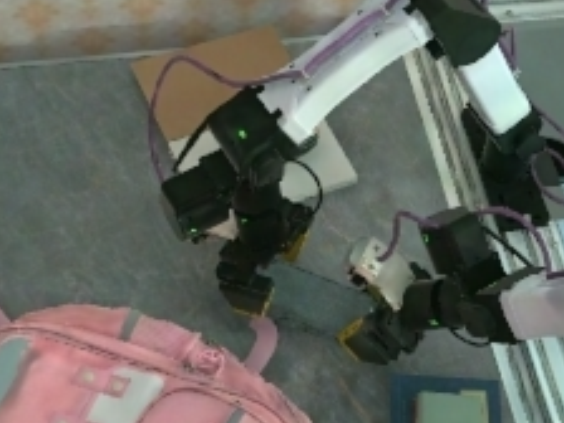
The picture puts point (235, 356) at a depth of 1.46 m.
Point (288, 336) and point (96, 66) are 0.48 m apart.
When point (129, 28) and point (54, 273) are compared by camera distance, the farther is point (129, 28).
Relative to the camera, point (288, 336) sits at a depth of 1.48 m.
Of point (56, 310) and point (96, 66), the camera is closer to point (56, 310).
